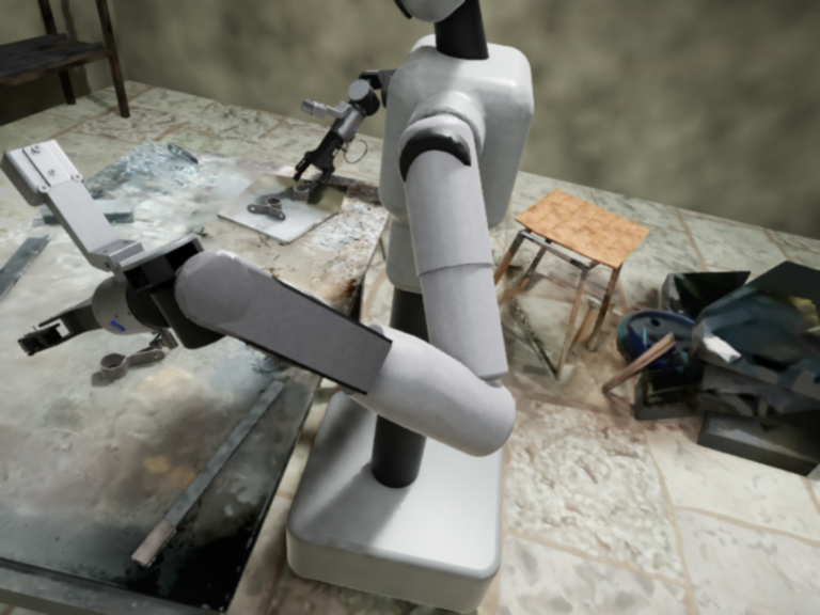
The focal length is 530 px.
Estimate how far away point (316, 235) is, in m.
1.229
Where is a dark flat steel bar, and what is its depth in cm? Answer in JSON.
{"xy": [31, 241], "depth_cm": 106.4}
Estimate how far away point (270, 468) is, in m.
0.744
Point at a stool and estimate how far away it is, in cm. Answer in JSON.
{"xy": [601, 246], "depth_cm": 197.1}
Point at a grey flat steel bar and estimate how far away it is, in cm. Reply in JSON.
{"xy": [190, 494], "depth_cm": 69.3}
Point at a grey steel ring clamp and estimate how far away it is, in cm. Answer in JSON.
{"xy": [104, 365], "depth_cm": 83.6}
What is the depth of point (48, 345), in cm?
52.7
